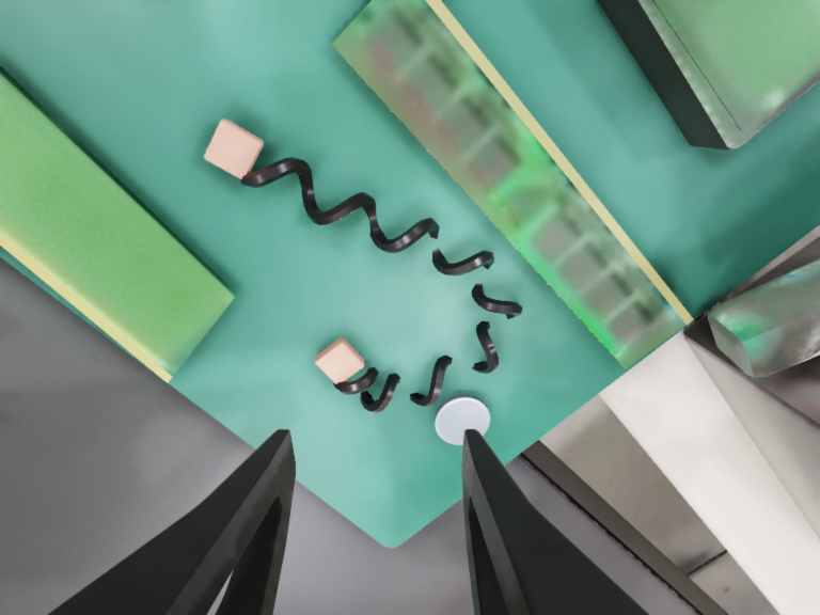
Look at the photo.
Input: How should I move — left/right, up/down — so the gripper aims at the black coiled cable at (238, 154)?
1: right: 4 centimeters; down: 6 centimeters
2: left: 4 centimeters; down: 6 centimeters
3: left: 4 centimeters; up: 6 centimeters
4: right: 4 centimeters; up: 6 centimeters
Output: 3
Input: How far is the coin battery at (463, 412) displaced sideways from the gripper fingers?
1: right: 3 centimeters
2: left: 3 centimeters
Output: 1
Input: Gripper needs to face the green ram stick at (572, 234). What's the shift across and up/down?
1: left: 6 centimeters; up: 3 centimeters
2: right: 6 centimeters; down: 3 centimeters
3: right: 6 centimeters; up: 3 centimeters
4: left: 6 centimeters; down: 3 centimeters
Output: 3
Input: Relative distance to fingertips: is the surface at (470, 74) or the surface at (411, 231) closer?
1: the surface at (411, 231)
2: the surface at (470, 74)
Output: 1
Input: Along the approach axis, how far is the coin battery at (463, 412) ahead of the jaws?
1: 3 centimeters
2: 5 centimeters
Output: 2
Input: Could you tell me how far to the left or right the surface at (58, 239) is from the fingers?
1: right: 9 centimeters
2: left: 9 centimeters
Output: 2
Input: From where this photo was taken, how far away is the green ram stick at (572, 234)?
1: 24 centimeters
2: 35 centimeters
3: 16 centimeters
Output: 3
